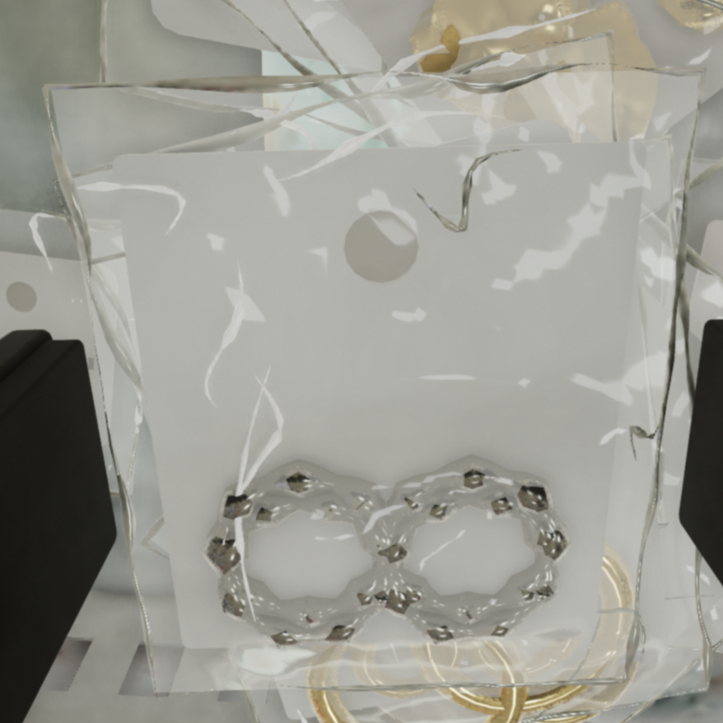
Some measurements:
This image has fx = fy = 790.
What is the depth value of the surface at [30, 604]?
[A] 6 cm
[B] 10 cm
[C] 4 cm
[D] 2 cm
[A]
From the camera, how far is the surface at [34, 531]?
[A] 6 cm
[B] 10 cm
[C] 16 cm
[A]
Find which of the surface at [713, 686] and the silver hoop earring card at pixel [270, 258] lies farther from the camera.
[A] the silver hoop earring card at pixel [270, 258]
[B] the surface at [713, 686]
[B]
